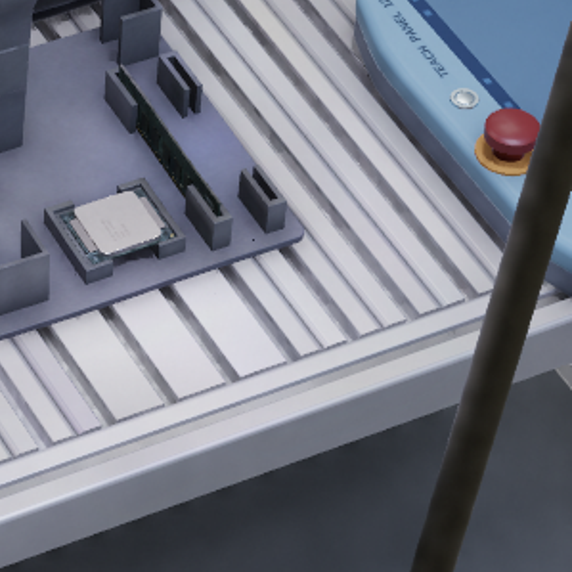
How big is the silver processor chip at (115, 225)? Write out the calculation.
True size: about 5.3 cm
Opposite edges: (76, 239), (156, 211)
Size in the image = sqrt((156 - 76)^2 + (239 - 211)^2) = 85 px
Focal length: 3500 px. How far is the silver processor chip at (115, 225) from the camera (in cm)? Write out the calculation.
Distance from the camera = focal length * true size / size in the image = 3500 * 5.3 / 85 = 218.2 cm
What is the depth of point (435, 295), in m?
2.050
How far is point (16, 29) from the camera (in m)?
2.050
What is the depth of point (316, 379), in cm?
200.8
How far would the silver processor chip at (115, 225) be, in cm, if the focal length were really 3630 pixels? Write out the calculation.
Distance from the camera = focal length * true size / size in the image = 3630 * 5.3 / 85 = 226.3 cm
